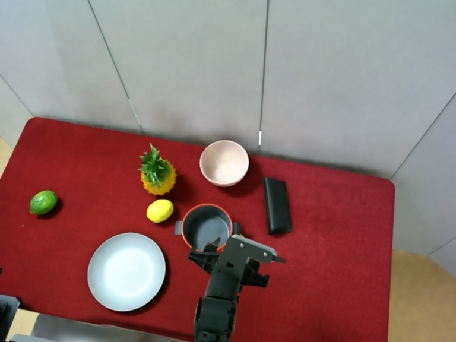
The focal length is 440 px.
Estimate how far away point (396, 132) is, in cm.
118.1
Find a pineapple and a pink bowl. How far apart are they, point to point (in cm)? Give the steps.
Pineapple: pixel (155, 183), depth ≈ 125.9 cm
Pink bowl: pixel (222, 161), depth ≈ 139.5 cm
Gap across the image ≈ 20.1 cm
Depth gap = 139.5 − 125.9 = 13.6 cm
Total distance = √(gap across the image² + depth gap²) = √(20.1² + 13.6²) = 24.3 cm
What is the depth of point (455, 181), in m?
1.347
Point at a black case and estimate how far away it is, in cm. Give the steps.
Location: (275, 214)
Opposite edges: (274, 178), (280, 233)
Span in the image = √((280 − 274)² + (233 − 178)²) = 55 px
Actual span ≈ 16.8 cm
Depth = focal length × actual span / span in the image = 440 × 16.8 / 55 = 134.4 cm
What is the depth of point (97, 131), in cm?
146.5
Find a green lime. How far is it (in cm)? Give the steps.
Location: (50, 199)
Opposite edges: (43, 191), (43, 213)
Span in the image = 213 − 191 = 22 px
Actual span ≈ 6.7 cm
Depth = focal length × actual span / span in the image = 440 × 6.7 / 22 = 134.0 cm
